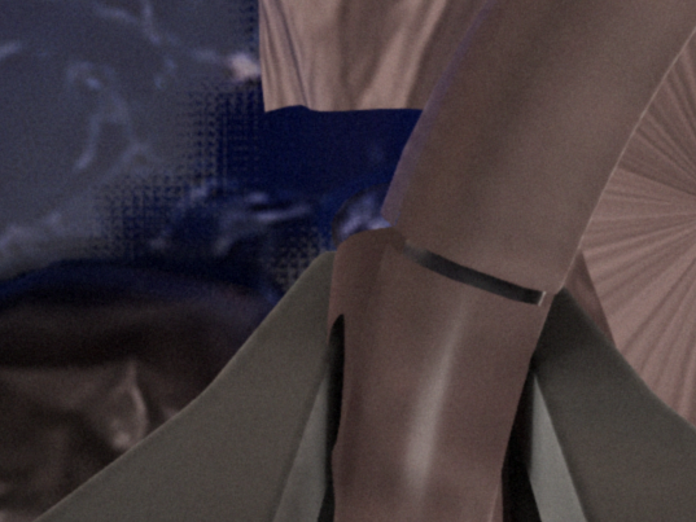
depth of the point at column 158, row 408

Roughly 338 millimetres from the viewpoint.

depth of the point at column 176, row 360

Roughly 337 millimetres from the viewpoint.

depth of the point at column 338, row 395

Roughly 104 millimetres from the viewpoint.

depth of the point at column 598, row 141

Roughly 88 millimetres from the viewpoint.

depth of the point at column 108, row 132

Roughly 373 millimetres from the viewpoint.

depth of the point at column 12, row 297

Roughly 360 millimetres from the viewpoint.

